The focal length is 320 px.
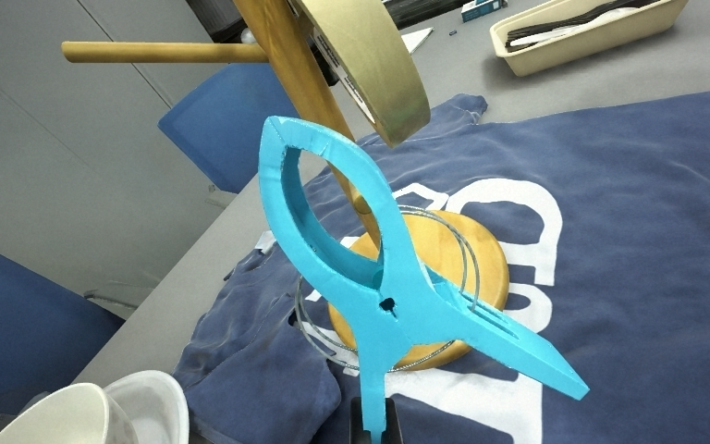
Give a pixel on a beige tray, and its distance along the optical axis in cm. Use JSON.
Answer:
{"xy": [577, 45], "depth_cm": 42.4}

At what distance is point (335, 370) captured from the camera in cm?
26.3

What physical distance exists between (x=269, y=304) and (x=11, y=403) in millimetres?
717

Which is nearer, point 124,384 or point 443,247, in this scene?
point 443,247

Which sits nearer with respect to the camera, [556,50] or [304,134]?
[304,134]

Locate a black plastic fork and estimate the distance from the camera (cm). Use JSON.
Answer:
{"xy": [536, 30], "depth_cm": 50.0}

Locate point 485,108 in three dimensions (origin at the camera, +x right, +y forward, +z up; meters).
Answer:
(0.184, 0.453, 0.160)

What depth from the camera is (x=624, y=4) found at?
1.420 feet

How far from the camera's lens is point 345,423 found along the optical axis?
0.235m

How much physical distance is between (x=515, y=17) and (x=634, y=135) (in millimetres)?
331

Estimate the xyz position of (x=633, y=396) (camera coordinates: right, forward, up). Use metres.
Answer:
(0.153, 0.176, -0.096)

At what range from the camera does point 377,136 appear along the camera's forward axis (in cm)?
51.7

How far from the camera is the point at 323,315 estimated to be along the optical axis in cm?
31.2

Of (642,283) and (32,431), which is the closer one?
(642,283)

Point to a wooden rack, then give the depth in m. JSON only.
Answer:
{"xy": [282, 41], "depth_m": 0.158}

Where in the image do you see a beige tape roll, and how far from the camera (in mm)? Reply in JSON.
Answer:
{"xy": [378, 80], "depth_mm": 136}

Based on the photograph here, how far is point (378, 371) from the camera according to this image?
0.097 meters

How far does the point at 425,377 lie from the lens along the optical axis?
0.232 m

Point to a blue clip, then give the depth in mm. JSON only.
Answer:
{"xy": [422, 299], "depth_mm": 90}

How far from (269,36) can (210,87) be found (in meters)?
0.885

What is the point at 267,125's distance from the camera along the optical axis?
7.8cm

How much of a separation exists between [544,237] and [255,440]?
277 millimetres
